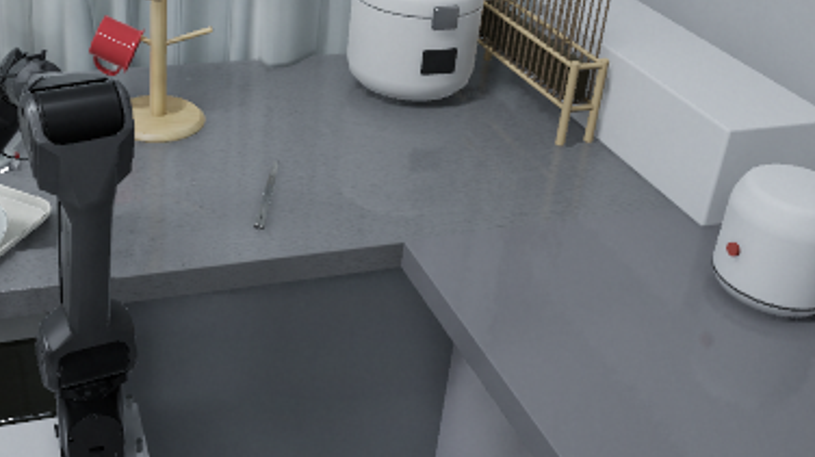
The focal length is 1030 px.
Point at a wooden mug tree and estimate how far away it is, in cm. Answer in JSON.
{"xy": [165, 118], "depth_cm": 162.7}
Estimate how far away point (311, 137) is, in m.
1.616
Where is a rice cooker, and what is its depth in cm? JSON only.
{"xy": [421, 9], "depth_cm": 163.6}
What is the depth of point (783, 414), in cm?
109.7
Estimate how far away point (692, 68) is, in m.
1.550
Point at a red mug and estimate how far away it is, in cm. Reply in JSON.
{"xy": [118, 48], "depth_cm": 156.6}
